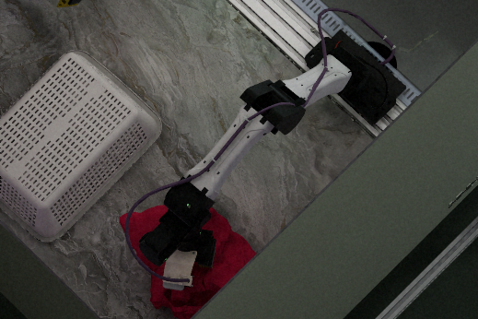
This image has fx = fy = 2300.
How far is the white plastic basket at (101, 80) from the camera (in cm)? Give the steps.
True span ≈ 25.5 cm
Edges: (17, 99), (107, 190)
Span in pixels = √((107 - 17)² + (190 - 99)²) = 128 px
Distance = focal length × true span / span in pixels = 2300 × 25.5 / 128 = 458.2 cm
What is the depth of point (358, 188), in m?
3.810
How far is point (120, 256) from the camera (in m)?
4.563
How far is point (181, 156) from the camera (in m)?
4.619
